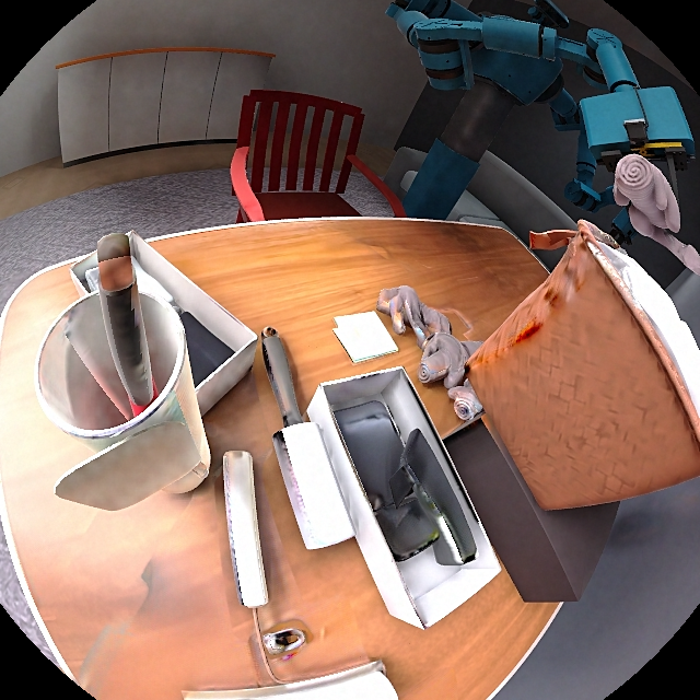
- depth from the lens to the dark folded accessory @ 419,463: 25 cm
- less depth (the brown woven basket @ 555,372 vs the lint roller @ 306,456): The brown woven basket
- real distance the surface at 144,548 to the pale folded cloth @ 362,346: 31 cm
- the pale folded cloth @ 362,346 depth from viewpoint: 36 cm
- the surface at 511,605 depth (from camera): 22 cm
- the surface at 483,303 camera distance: 53 cm
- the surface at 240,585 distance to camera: 16 cm
